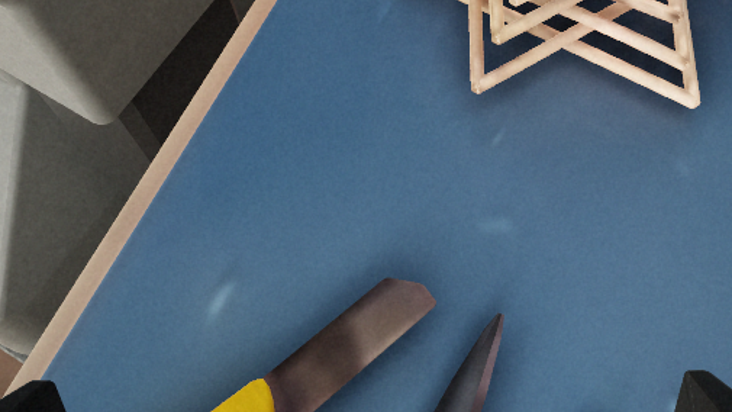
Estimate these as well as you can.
How much do the fingers need to go left or right to get in line with the spot at pixel (313, 144)?
left 3.1 cm
If we only count the gripper's forward direction, how far is the spot at pixel (313, 144) from the fingertips?
roughly 16.8 cm
